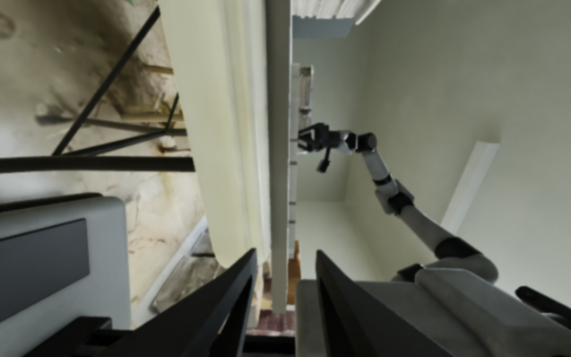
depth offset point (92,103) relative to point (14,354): -2.7 inches
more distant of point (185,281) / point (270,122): point (185,281)
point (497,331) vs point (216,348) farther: point (497,331)
